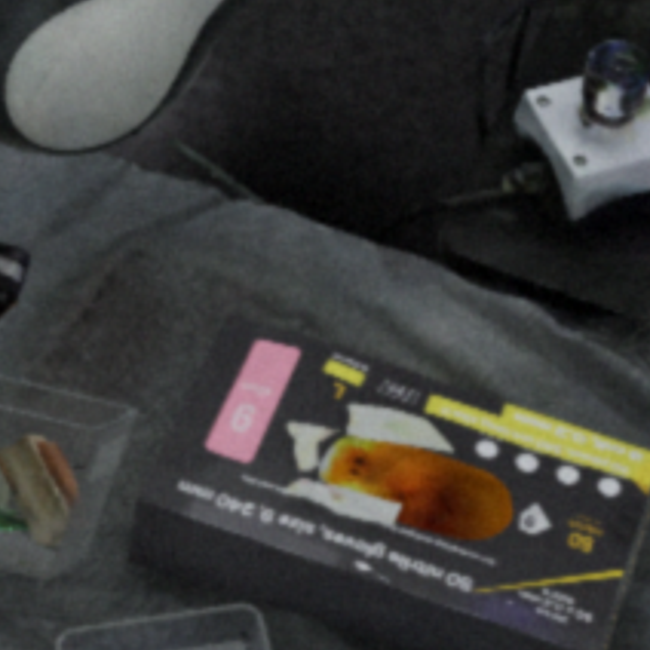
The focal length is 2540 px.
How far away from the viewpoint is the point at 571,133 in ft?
4.784

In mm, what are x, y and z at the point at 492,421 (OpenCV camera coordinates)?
(86, 50, 1326)

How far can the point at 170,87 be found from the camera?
0.948 meters

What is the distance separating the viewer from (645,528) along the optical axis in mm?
1347

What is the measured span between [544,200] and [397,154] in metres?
0.994

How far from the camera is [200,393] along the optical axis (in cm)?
132.4

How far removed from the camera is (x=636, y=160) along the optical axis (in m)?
1.449

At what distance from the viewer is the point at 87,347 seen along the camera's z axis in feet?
4.621

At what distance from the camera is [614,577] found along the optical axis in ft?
4.181

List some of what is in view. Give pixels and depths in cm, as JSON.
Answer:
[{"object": "stop switch box", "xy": [620, 170], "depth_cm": 144.8}]

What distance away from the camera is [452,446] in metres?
1.313

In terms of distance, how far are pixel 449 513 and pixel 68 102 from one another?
1.442 ft

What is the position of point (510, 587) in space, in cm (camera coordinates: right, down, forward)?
(9.1, 12.9, 126.6)
